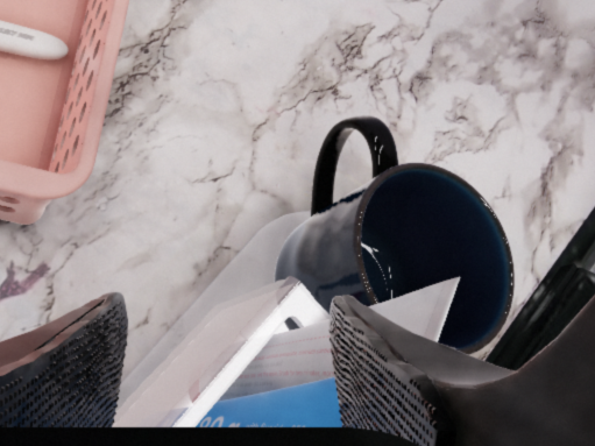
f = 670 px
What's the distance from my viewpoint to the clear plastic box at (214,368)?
9.6 inches.

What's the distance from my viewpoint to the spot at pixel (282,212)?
15.0 inches.

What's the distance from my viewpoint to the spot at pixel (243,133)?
15.1 inches.

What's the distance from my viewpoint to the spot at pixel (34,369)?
3.4 inches.

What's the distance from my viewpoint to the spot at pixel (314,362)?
8.7 inches.

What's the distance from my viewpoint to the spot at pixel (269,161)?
15.2 inches.

